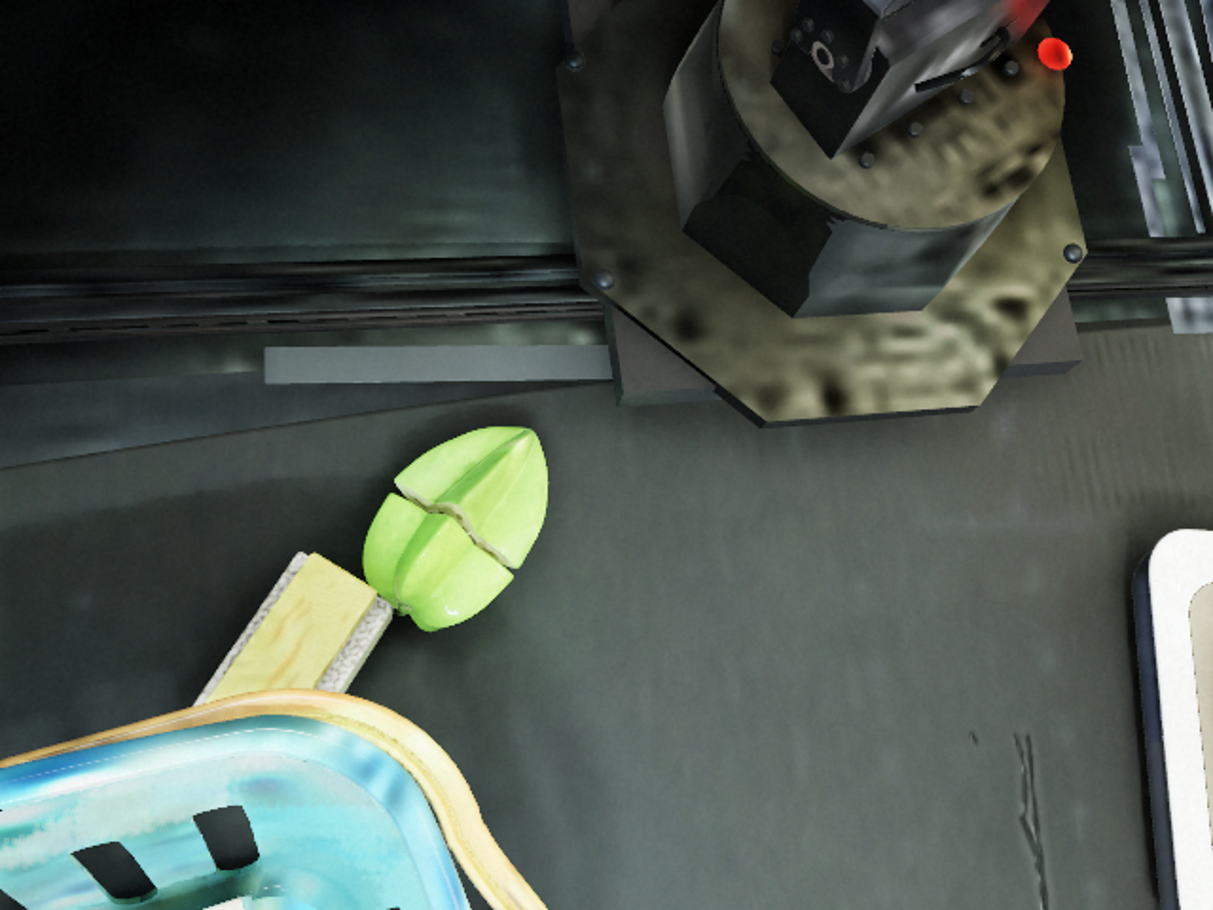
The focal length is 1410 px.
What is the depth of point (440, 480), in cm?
47.9
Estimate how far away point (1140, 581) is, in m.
0.539
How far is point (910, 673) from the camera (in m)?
0.530
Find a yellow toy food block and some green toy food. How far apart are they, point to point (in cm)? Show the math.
Yellow toy food block: at (298, 613), depth: about 45.2 cm
Green toy food: at (421, 577), depth: about 45.7 cm
Gap in the image plane: about 4.0 cm
Depth gap = 45.7 - 45.2 = 0.5 cm
Distance = sqrt(gap in the image plane^2 + depth gap^2) = sqrt(4.0^2 + 0.5^2) = 4.0 cm
